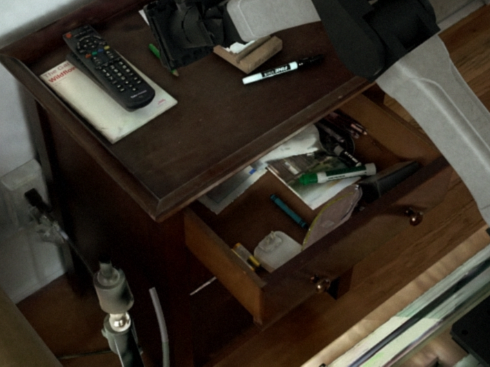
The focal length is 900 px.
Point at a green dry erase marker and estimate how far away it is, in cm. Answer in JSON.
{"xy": [350, 170], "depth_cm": 139.0}
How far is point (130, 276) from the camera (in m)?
1.559
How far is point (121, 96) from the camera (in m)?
1.305
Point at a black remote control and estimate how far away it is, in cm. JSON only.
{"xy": [79, 39], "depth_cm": 140.4}
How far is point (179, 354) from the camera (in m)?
1.560
